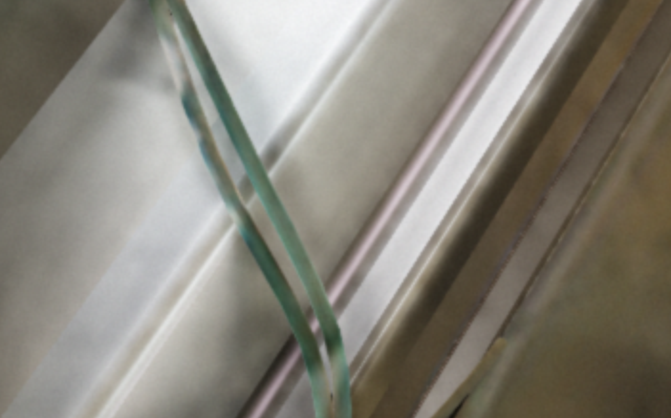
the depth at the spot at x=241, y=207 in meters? 0.34m
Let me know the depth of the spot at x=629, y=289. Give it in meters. 1.21m
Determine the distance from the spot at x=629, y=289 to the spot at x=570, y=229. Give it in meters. 0.06m
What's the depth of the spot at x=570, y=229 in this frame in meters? 1.23m
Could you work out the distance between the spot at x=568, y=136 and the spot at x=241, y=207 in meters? 0.94m
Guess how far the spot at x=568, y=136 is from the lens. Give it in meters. 1.26m
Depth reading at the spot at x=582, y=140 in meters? 1.09m
